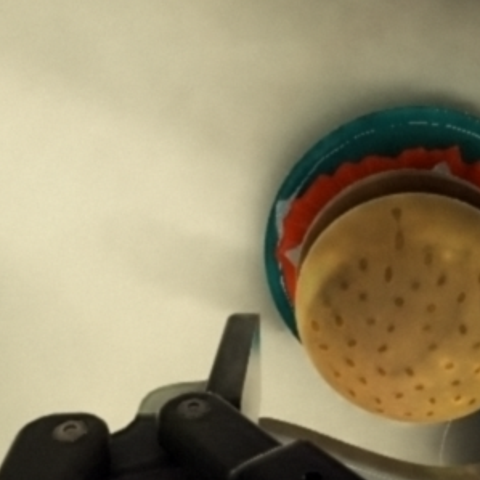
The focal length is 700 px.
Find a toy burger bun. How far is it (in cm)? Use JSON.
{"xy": [423, 281], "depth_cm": 17.2}
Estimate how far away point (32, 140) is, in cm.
24.0
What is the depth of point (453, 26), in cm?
22.6
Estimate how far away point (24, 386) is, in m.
0.263
